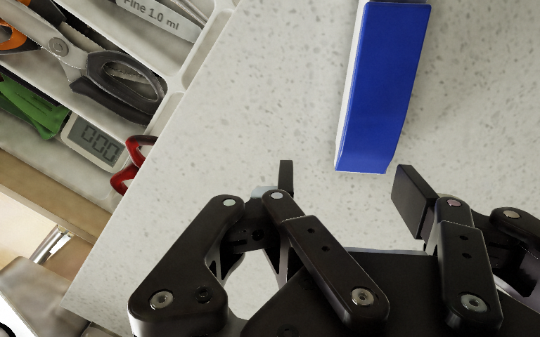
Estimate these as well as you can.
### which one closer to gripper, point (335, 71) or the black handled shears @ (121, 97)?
Point (335, 71).

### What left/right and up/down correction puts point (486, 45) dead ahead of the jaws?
Right 8.6 centimetres, up 6.6 centimetres.

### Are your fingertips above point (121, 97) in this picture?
No.

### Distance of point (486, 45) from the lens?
About 17.9 centimetres.

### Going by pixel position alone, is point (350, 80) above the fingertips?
Yes.

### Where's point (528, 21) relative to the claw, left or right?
Right.

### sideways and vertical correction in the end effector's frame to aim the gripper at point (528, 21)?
Right 10.5 centimetres, up 7.9 centimetres.

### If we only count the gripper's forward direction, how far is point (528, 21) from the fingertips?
About 4.4 centimetres.

